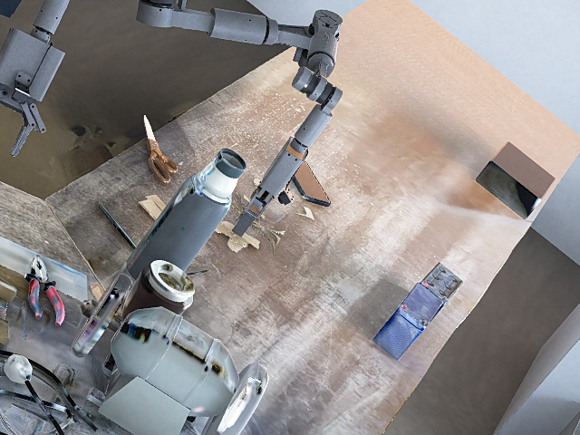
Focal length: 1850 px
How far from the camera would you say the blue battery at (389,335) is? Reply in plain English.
In this image, the depth of the blue battery at (389,335) is roughly 12.2ft.
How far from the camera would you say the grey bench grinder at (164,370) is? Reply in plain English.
In this image, the depth of the grey bench grinder at (164,370) is roughly 9.7ft.
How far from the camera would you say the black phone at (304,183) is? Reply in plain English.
In this image, the depth of the black phone at (304,183) is roughly 13.4ft.
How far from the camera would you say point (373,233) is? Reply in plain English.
In this image, the depth of point (373,233) is roughly 13.6ft.
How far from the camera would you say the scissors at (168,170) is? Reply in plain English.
In this image, the depth of the scissors at (168,170) is roughly 12.4ft.
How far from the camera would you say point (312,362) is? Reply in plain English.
In this image, the depth of point (312,362) is roughly 11.5ft.
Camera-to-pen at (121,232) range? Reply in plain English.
The camera is separated from the pen at (121,232) by 11.3ft.
